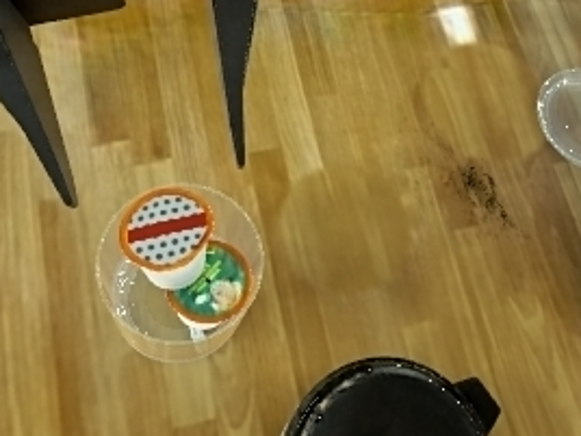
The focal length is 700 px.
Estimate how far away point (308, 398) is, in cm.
38.8
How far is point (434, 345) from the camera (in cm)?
48.3
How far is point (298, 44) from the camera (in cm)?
56.3
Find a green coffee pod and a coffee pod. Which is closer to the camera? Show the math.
Green coffee pod: at (220, 283), depth ≈ 41.0 cm
Coffee pod: at (157, 246), depth ≈ 36.9 cm
Depths: 36.9 < 41.0
Answer: coffee pod
